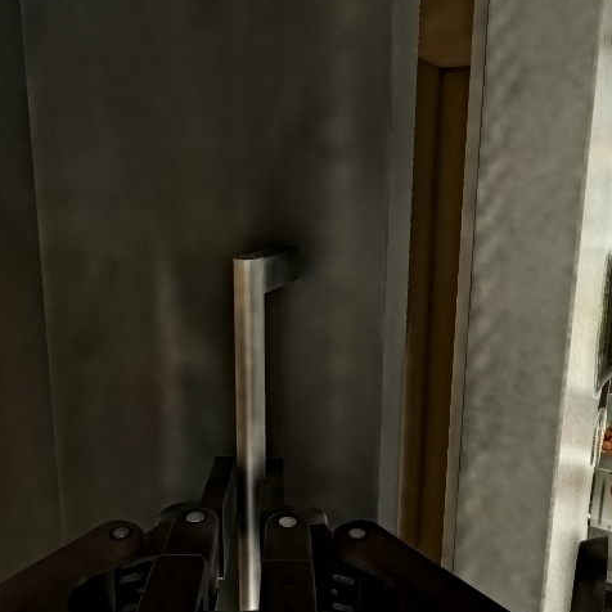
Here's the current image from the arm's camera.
In this image, the depth of the small black skillet at (593, 611) is roughly 504 millimetres.
As the crow flies, pixel (351, 70) to the small black skillet at (593, 611) is 504 millimetres.
The straight-line distance between pixel (192, 493) and pixel (356, 585) is 108 millimetres.
In the real scene, pixel (341, 301) and pixel (397, 152) are separated by 50 millimetres, point to point.
The photo places pixel (106, 338) at a depth of 251 millimetres.
Straight-line distance, pixel (106, 338) to pixel (40, 439): 226 millimetres.
